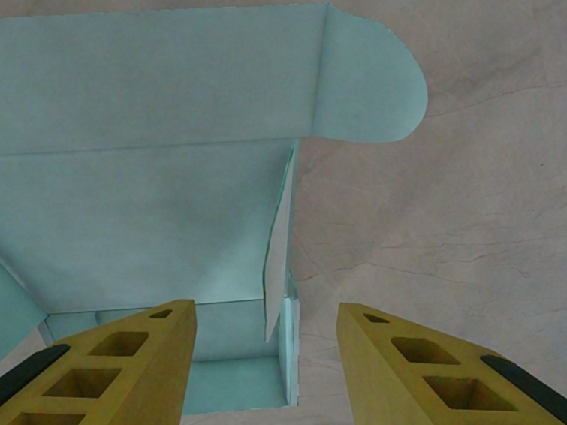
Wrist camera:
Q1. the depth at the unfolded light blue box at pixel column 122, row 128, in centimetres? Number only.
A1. 8.2

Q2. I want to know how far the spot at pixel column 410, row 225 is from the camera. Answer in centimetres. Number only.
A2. 22.1

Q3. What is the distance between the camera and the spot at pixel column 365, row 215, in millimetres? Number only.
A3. 209

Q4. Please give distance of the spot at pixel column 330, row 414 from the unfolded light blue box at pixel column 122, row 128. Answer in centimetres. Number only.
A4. 33.7

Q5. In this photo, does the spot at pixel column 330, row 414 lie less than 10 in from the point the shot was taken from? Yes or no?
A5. No

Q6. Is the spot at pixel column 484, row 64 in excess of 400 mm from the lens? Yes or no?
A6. No

